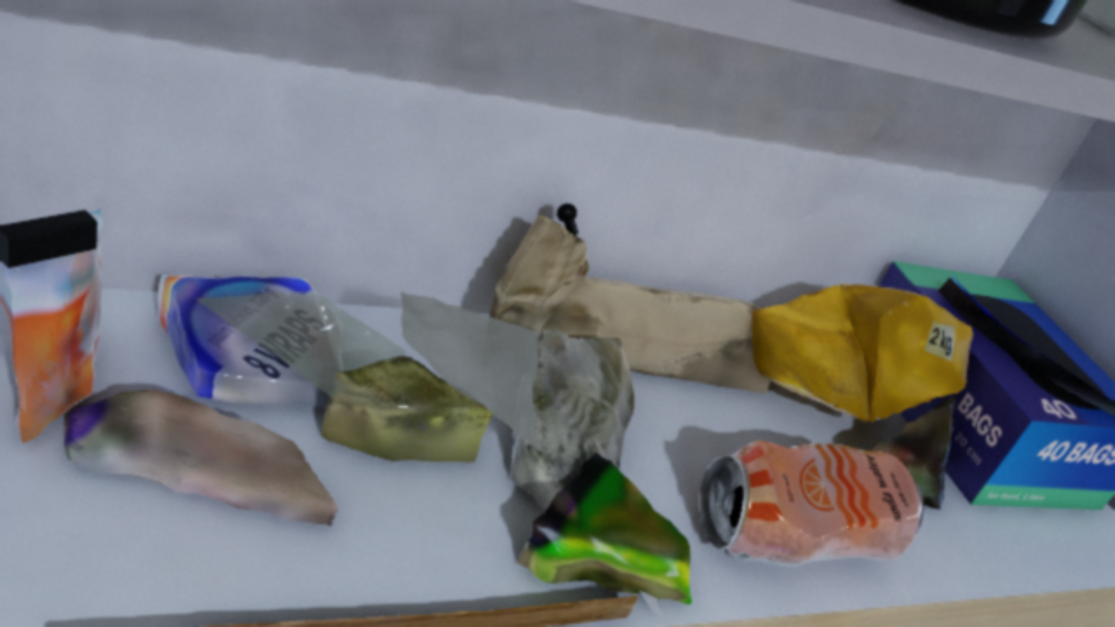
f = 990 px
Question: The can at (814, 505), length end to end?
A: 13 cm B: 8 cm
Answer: A

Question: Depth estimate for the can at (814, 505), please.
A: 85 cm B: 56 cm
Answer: B

